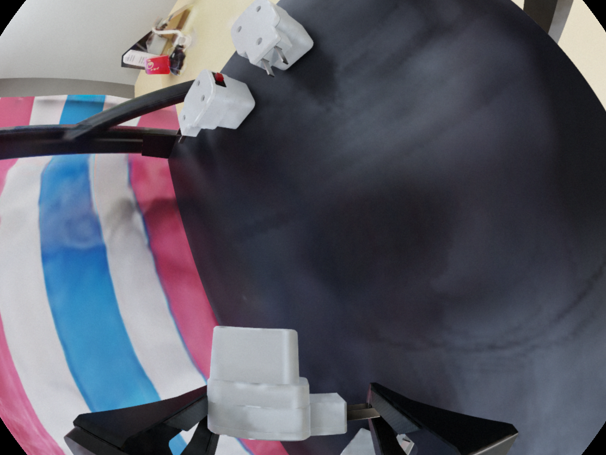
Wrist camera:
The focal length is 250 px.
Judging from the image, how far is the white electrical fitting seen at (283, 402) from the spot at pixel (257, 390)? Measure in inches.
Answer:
around 0.4 inches
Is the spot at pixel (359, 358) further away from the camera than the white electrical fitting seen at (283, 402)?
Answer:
yes
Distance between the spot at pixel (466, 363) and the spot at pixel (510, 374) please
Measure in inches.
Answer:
around 1.3 inches
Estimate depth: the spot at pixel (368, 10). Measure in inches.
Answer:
around 5.0 inches
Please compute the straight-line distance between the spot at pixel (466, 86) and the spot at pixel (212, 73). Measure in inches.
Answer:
around 7.4 inches
